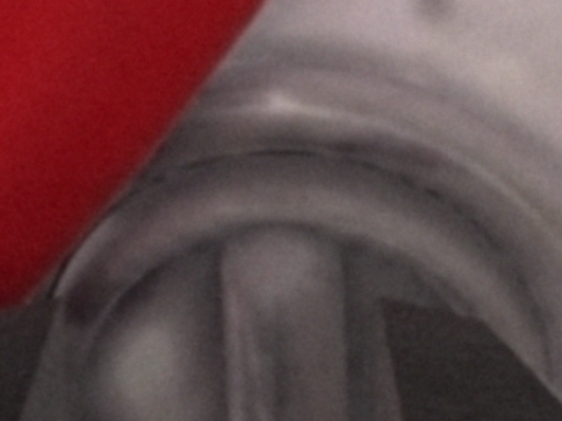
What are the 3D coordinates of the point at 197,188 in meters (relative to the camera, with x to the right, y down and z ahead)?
(-0.006, -0.002, 0.142)

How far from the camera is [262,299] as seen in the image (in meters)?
0.133

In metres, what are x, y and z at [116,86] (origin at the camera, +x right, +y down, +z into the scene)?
(-0.011, -0.009, 0.130)

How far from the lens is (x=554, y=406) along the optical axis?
0.353ft

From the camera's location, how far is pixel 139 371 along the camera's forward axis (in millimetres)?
149

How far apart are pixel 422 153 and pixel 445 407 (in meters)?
0.035

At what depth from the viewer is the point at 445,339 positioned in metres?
0.119

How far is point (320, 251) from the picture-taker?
0.140 meters

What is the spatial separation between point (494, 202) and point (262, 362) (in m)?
0.021

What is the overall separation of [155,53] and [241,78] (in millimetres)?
12

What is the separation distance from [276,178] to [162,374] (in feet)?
0.064

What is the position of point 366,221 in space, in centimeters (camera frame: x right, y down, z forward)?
(0.6, 0.1, 13.9)

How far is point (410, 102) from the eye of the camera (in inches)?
5.47

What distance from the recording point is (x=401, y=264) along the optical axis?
0.466ft

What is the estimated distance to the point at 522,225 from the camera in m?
0.141

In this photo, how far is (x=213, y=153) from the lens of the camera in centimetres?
14.2
